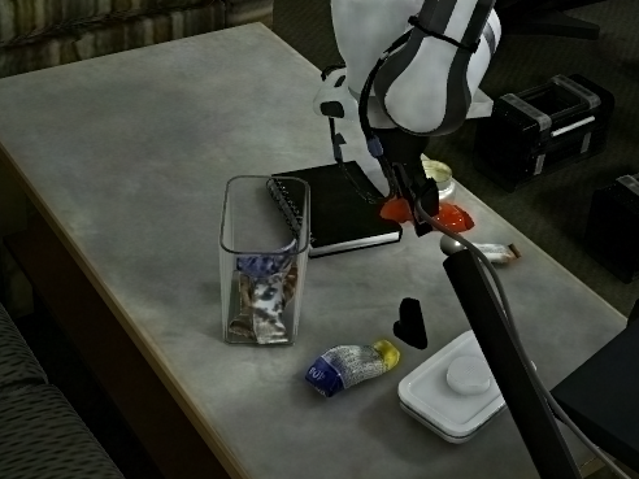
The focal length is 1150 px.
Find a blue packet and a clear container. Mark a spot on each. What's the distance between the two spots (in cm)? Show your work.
Blue packet: at (373, 357), depth ≈ 136.0 cm
Clear container: at (261, 284), depth ≈ 133.8 cm
Offset across the image ≈ 15.7 cm
Depth offset = 136.0 - 133.8 = 2.2 cm
Total distance = √(offset across the image² + depth offset²) = √(15.7² + 2.2²) = 15.9 cm
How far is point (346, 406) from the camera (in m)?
1.325
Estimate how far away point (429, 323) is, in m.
1.465
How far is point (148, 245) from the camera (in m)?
1.541
